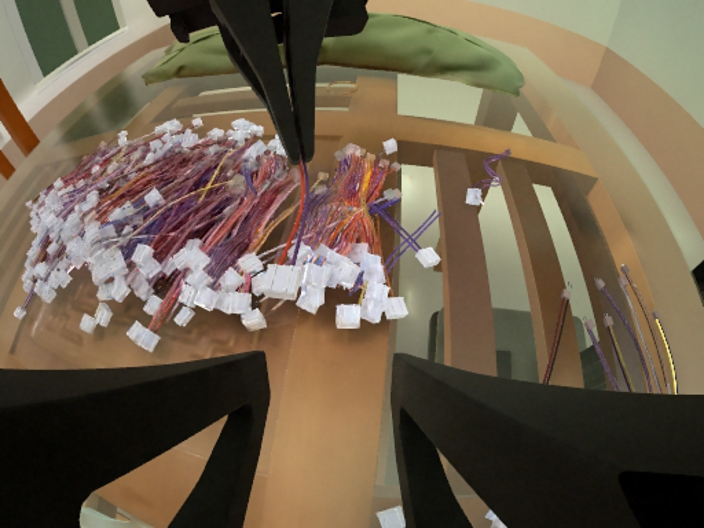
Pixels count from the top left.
Please determine how far apart the white plastic housing at [288, 289] and pixel [164, 59] are.
19.4 in.

Quick one: depth of the white plastic housing at [288, 289]?
3.3 in.

does pixel [358, 215] sit further than 3.9 in away from the lens
Yep.

I want the one farther from the camera, pixel [164, 59] or the green cloth at [444, 46].
Pixel [164, 59].

